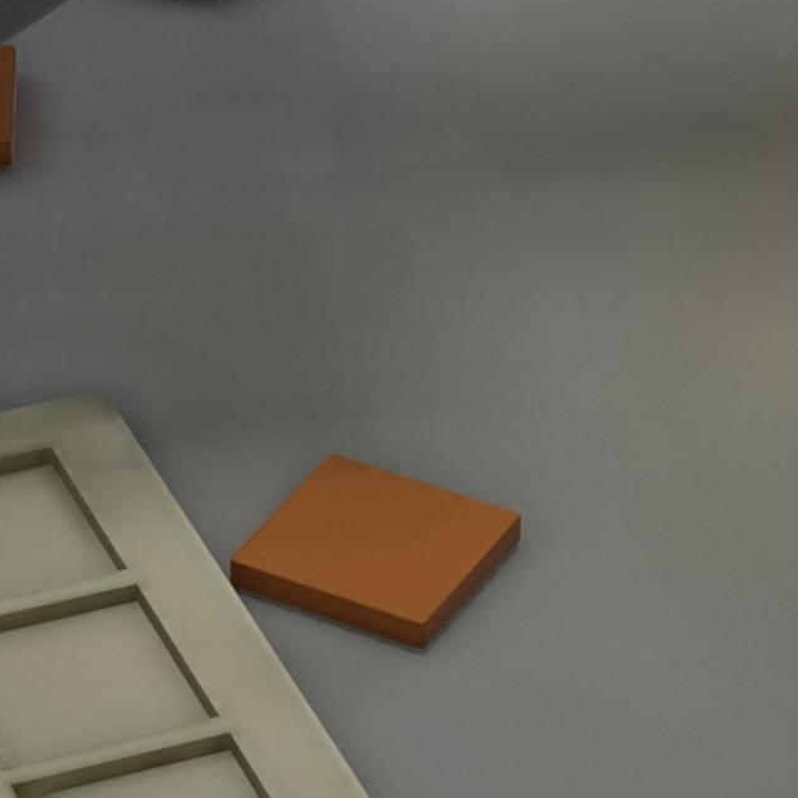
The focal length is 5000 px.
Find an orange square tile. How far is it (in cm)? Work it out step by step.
Position in the image: (393, 542)
Endpoints: (272, 515), (480, 584)
Size in the image = sqrt((480 - 272)^2 + (584 - 515)^2) = 219 px
Physical size: about 2.6 cm
Distance from the camera = focal length * physical size / size in the image = 5000 * 2.6 / 219 = 59.4 cm
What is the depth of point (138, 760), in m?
0.542
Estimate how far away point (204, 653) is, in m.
0.557
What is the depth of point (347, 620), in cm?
56.9
